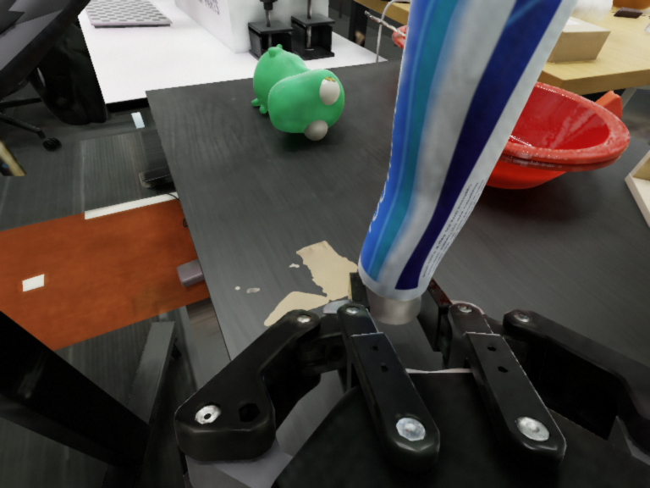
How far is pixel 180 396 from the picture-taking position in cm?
84.1

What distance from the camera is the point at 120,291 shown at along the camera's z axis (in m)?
1.048

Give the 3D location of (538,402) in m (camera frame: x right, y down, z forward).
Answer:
(0.049, 0.036, 0.075)

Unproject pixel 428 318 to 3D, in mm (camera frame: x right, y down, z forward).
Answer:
(46, 33, 146)

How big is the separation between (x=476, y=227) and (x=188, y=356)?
2.908 ft

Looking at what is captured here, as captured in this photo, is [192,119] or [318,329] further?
[192,119]

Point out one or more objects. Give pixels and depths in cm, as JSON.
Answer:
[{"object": "toothpaste tube", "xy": [477, 41], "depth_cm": 7.1}, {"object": "red bowl", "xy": [507, 177], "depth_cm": 27.3}, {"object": "green toy", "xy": [295, 111], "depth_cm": 30.0}, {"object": "chair", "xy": [34, 129], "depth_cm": 151.0}]

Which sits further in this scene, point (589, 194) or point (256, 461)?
point (589, 194)

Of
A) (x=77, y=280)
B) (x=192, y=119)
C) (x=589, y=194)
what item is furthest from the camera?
(x=77, y=280)

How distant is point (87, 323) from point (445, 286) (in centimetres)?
110.0

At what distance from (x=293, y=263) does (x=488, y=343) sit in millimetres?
147

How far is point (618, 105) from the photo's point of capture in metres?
0.349

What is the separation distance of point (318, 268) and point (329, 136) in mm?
181

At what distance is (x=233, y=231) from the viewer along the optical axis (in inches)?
9.51

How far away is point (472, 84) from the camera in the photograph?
76 mm

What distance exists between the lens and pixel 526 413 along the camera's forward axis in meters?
0.072

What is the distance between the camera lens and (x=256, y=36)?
0.746 metres

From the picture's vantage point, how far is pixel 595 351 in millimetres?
99
